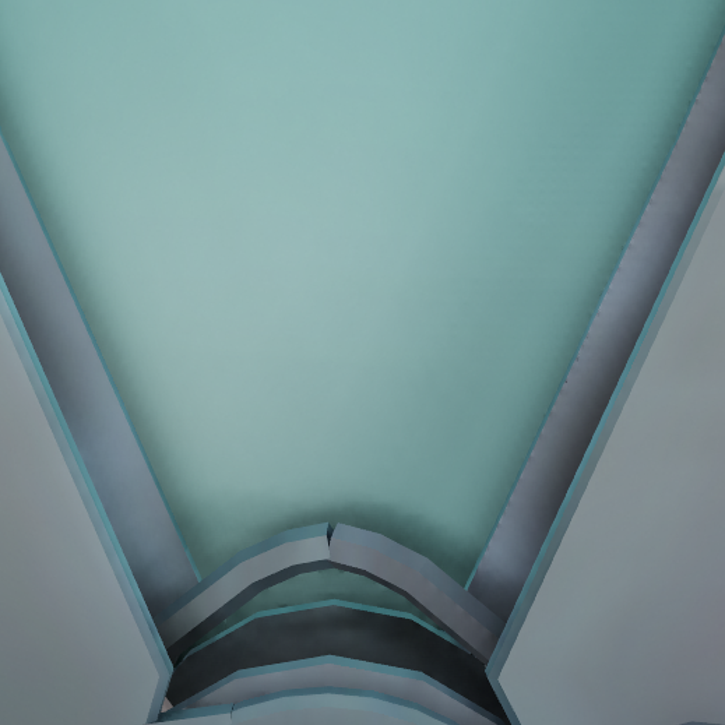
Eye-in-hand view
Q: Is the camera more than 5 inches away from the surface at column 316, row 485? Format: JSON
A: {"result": false}
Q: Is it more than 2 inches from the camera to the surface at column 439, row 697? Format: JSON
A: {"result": true}
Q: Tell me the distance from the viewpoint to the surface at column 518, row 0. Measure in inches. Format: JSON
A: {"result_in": 3.5}
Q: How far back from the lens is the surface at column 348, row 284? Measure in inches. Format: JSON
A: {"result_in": 3.5}
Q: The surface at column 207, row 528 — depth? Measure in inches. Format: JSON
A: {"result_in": 3.5}
